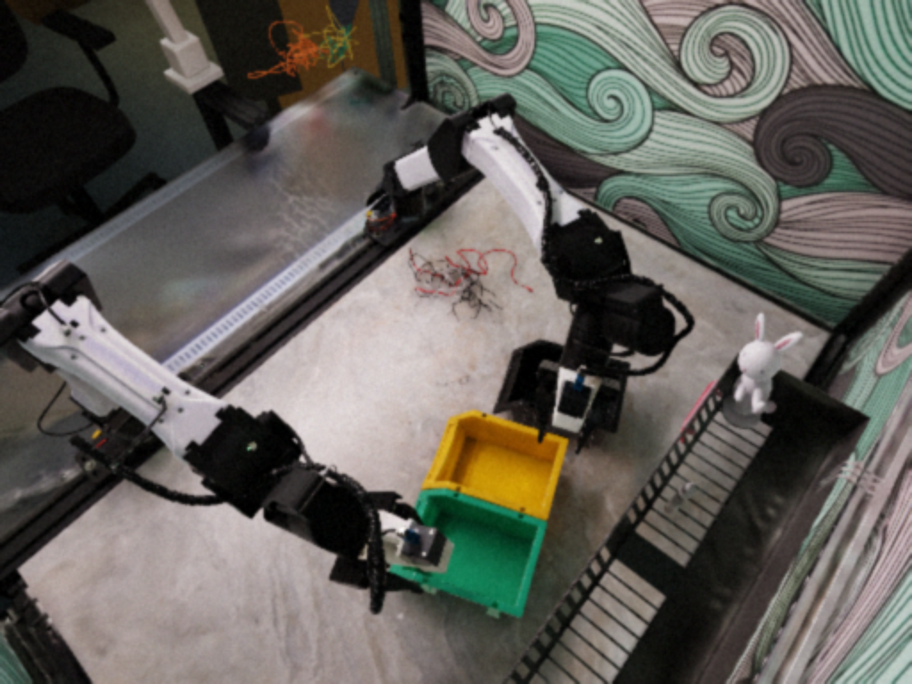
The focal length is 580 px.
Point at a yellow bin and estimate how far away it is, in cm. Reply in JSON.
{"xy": [488, 469], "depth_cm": 86.2}
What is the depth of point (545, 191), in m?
0.669
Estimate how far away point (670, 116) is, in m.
0.989
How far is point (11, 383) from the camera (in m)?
0.974
